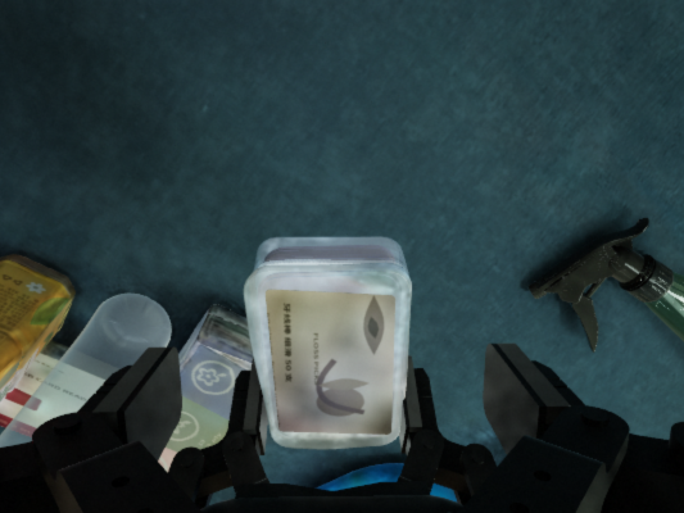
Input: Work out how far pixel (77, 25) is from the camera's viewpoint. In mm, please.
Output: 304 millimeters.
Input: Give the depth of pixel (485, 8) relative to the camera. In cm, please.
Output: Close to 30.6 centimeters.
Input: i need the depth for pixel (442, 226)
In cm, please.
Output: It's roughly 36.6 centimeters from the lens.
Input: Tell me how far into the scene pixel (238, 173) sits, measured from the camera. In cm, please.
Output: About 34.6 centimeters from the camera.
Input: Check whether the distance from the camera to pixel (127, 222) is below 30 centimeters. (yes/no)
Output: No.
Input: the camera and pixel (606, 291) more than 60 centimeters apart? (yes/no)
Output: No.
